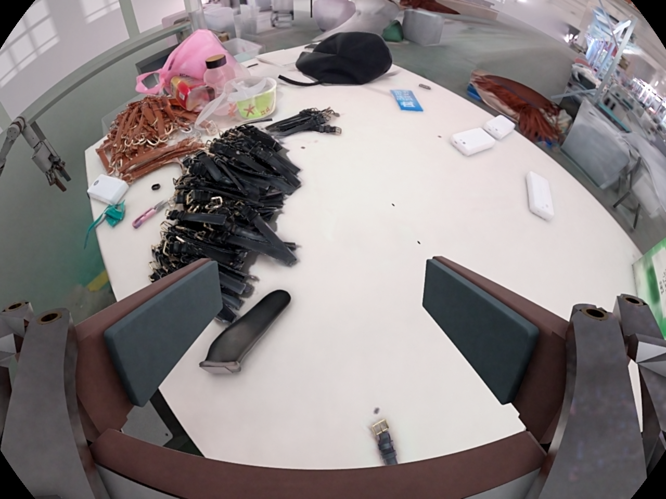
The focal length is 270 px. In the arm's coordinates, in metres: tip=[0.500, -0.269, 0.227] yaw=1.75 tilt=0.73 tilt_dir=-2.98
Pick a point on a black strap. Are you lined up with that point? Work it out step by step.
Black strap: pixel (270, 234)
Spot straight below the gripper: (323, 359)
Error right in the picture: about -0.092 m
Error up in the picture: about 0.209 m
Picture right, in the arm's axes = (cos(yaw), sin(yaw)) = (cos(1.75), sin(1.75)) = (-0.178, 0.984)
Picture up, in the arm's axes = (-sin(yaw), cos(yaw)) = (-0.984, -0.178)
Move = error right * picture right + error up * picture up = -0.092 * (-0.178, 0.984) + 0.209 * (-0.984, -0.178) = (-0.189, -0.128) m
New position = tip + move = (0.500, -0.269) + (-0.189, -0.128) = (0.311, -0.397) m
Length of the move = sqrt((-0.189)^2 + (-0.128)^2) = 0.228 m
Lined up (within 0.02 m)? 0.228 >= 0.02, so no
